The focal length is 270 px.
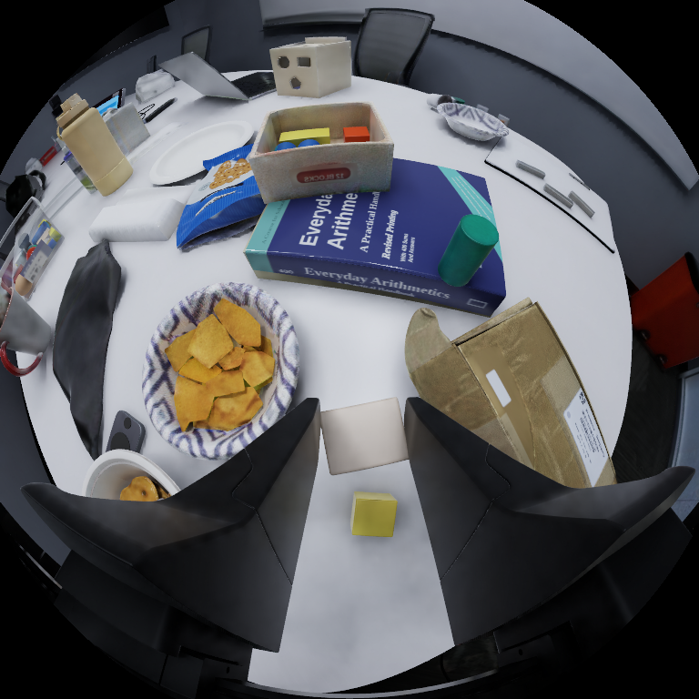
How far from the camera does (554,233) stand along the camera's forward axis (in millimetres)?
294

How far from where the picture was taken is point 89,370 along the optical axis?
0.214m

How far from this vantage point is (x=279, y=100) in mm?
441

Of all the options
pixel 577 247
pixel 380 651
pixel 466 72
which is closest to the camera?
pixel 380 651

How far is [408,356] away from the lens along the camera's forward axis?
185 mm

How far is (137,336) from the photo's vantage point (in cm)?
24.1

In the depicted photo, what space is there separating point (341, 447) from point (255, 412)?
0.137 m

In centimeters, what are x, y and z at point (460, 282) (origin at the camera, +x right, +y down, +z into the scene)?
(9.0, -5.5, 20.3)

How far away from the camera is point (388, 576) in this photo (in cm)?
17.0

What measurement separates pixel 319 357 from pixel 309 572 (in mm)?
193

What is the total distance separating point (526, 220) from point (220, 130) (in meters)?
0.596

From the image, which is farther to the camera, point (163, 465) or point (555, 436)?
point (163, 465)

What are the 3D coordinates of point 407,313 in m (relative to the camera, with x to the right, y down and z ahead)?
(0.054, -0.034, 0.247)

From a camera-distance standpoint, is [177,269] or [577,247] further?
[577,247]

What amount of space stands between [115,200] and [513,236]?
0.711 metres

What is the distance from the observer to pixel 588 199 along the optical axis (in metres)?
0.332

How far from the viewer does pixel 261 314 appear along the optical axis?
0.219m
